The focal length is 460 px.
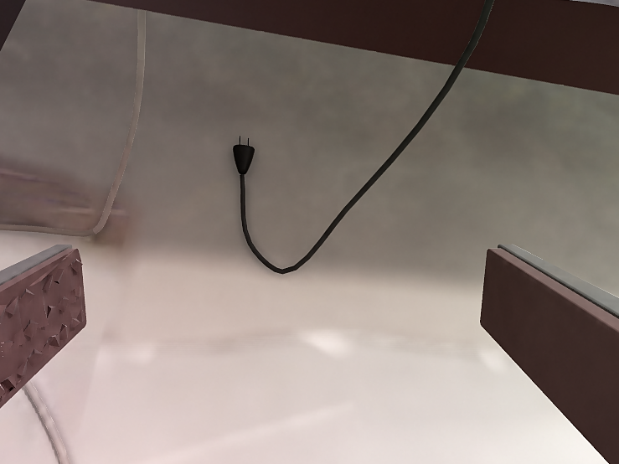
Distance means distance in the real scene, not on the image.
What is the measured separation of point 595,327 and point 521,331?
2.3 cm

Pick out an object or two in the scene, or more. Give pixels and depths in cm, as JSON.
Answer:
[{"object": "black appliance cord", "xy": [242, 152], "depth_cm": 62.3}]

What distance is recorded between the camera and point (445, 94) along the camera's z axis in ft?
1.289

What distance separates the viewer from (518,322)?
3.68 inches

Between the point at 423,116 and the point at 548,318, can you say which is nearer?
the point at 548,318

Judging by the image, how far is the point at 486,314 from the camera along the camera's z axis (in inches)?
4.30

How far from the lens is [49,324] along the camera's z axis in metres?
0.093

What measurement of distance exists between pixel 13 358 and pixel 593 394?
0.096 m

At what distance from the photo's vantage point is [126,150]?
51.3cm

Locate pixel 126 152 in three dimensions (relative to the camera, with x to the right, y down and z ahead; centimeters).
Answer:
(-20.7, -9.0, 51.4)

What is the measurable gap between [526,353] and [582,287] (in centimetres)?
1.8

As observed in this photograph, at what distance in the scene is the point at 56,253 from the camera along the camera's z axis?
100 millimetres

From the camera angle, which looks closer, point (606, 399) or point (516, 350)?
point (606, 399)

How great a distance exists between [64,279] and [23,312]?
16 millimetres

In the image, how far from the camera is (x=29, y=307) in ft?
0.281

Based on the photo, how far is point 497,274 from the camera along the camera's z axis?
0.338 feet

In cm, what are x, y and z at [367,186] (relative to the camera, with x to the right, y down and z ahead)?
(5.9, -4.7, 47.5)
